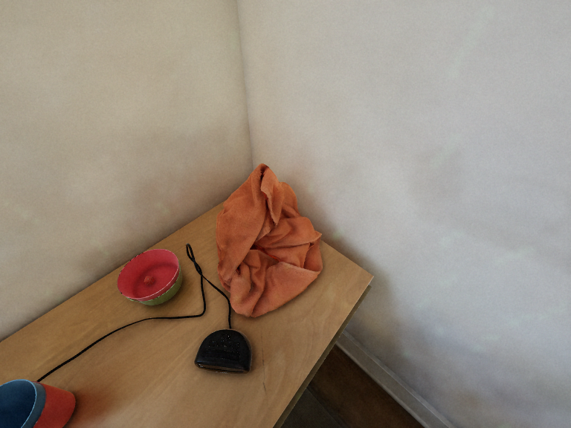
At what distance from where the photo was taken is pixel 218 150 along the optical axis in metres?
0.618

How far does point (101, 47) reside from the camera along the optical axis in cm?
34.2

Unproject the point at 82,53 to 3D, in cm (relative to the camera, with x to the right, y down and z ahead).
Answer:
(-30.9, -24.3, 33.1)

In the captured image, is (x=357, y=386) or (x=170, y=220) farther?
(x=357, y=386)

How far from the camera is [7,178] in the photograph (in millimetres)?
338

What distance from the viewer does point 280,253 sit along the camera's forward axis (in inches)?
20.37

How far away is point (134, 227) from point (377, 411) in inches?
47.48

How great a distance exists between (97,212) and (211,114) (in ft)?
1.101

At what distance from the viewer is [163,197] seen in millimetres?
563

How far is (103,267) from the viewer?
536mm

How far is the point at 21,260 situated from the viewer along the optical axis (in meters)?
0.405

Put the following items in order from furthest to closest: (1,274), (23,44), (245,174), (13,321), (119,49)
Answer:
(245,174) → (13,321) → (1,274) → (119,49) → (23,44)

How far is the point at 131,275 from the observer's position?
488mm

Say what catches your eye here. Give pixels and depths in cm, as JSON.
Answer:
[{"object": "red cup", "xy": [64, 404], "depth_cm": 34.2}, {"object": "orange cloth", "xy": [268, 238], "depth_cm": 50.7}, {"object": "green bowl", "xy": [160, 298], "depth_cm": 45.7}, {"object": "pink bowl", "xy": [163, 279], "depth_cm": 50.8}]

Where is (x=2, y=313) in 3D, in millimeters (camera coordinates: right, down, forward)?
(-552, 195, 425)

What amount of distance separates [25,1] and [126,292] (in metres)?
0.468

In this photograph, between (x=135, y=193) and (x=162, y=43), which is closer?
(x=162, y=43)

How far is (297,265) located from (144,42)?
1.700 ft
